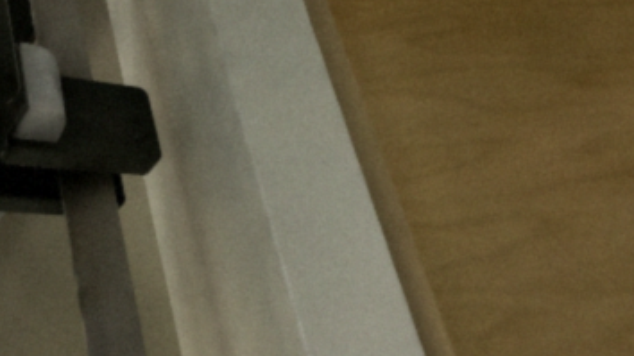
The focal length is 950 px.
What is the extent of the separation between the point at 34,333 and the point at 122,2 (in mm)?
727

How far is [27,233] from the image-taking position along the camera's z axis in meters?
1.020

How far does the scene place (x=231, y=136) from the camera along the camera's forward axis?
177 mm

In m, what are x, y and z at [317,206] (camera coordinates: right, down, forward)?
(0.000, 0.005, 0.162)

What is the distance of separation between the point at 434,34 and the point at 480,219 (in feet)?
0.241

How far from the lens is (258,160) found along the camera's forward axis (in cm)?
16.5

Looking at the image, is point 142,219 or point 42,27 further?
point 142,219

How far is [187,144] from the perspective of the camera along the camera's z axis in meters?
0.226

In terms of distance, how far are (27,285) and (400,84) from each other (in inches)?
30.02

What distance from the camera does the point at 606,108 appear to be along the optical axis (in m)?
0.331

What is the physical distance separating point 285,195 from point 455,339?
0.128 meters

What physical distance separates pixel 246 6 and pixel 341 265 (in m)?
0.057

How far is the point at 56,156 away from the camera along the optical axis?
20.7cm

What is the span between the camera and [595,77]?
1.108ft

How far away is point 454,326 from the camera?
0.276 m

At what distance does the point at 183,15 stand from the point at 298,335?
8.7 centimetres

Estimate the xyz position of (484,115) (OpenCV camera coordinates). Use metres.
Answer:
(0.056, -0.021, 0.319)

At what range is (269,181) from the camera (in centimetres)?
16.3

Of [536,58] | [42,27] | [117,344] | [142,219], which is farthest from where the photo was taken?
[142,219]

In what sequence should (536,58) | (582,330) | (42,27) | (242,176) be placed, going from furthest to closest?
(536,58), (582,330), (42,27), (242,176)

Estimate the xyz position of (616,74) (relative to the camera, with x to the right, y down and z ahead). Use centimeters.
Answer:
(10.6, -3.7, 34.1)

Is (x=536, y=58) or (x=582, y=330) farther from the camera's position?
(x=536, y=58)
